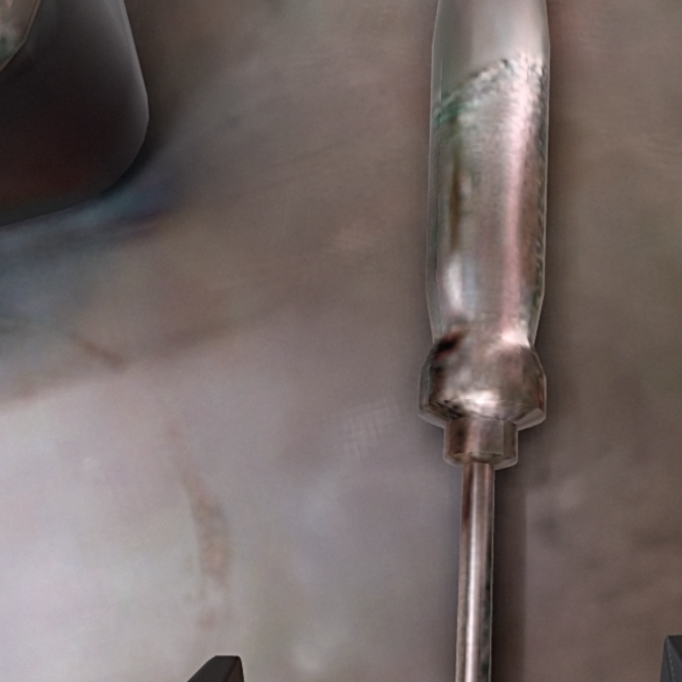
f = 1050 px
Q: Tell me the distance from the viewpoint to the surface at (17, 118). [inches] Reply in plain English.
A: 7.5 in, roughly.
Q: If you stretched a string from the screwdriver at (474, 35) straight to the surface at (437, 214), how long would it be, in inches? Reply in plain English.
A: About 1.5 in apart.
Q: Quick one: depth of the screwdriver at (474, 35), in inches? Reply in plain English.
A: 8.4 in, roughly.
Q: Is it the surface at (437, 214) or the surface at (51, 1) that's closer to the camera? Reply in plain English.
A: It looks like the surface at (51, 1) is nearer.
Q: Tell me which of the surface at (54, 112) and the surface at (226, 660) sits nearer to the lens. Reply in plain English.
A: It's the surface at (226, 660).
Q: Can you estimate how far the surface at (51, 1) is from the surface at (54, 112), in inches? Reply in plain English.
A: 1.3 in or so.
Q: Depth estimate for the surface at (488, 413), please. [inches] Reply in plain English.
A: 7.5 in or so.
